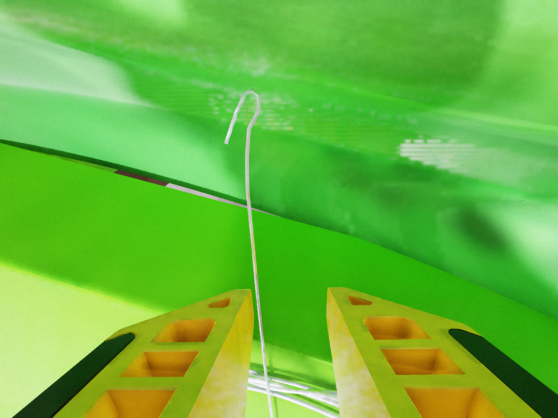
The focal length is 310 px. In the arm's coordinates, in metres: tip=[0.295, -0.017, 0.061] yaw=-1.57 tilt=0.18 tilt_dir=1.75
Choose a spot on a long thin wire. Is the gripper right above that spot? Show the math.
Long thin wire: pixel (232, 125)
Where the gripper would land: (318, 174)
Error right in the image: about -0.018 m
Error up in the image: about 0.050 m
Image right, in the arm's axes = (cos(yaw), sin(yaw)) = (cos(-1.57), sin(-1.57)) = (0.001, -1.000)
Image up, in the arm's axes = (-sin(yaw), cos(yaw)) = (1.000, 0.001)
Move = error right * image right + error up * image up = -0.018 * (0.001, -1.000) + 0.050 * (1.000, 0.001) = (0.050, 0.018) m
Goal = tip + move = (0.295, -0.017) + (0.050, 0.018) = (0.345, 0.001) m
Length of the move = sqrt(0.050^2 + 0.018^2) = 0.053 m
Lined up (within 0.02 m)? 0.053 >= 0.02, so no
